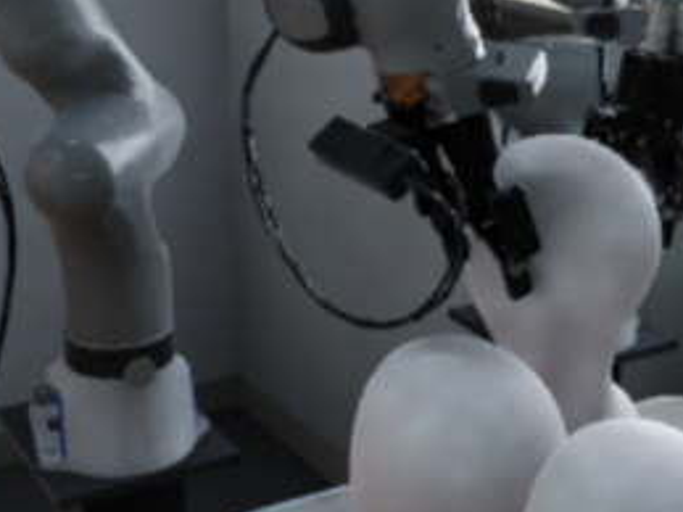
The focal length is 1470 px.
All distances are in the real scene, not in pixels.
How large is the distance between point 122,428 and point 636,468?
706mm

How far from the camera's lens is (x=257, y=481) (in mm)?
3038

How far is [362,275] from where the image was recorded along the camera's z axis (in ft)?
9.144

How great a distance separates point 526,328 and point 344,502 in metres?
0.343

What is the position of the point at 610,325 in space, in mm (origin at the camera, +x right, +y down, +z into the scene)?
(229, 60, 1247)

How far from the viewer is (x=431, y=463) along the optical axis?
1.099 m

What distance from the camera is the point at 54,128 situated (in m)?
1.407

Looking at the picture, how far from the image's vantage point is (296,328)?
10.093 feet

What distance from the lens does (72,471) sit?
1.566 metres

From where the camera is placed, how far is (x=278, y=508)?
4.893ft

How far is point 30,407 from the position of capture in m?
1.692

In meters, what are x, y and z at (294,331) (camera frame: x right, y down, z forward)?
(-0.098, 0.155, 3.089)

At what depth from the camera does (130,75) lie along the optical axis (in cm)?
149.2

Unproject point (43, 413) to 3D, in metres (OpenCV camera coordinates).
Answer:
(-0.331, 0.173, 1.676)
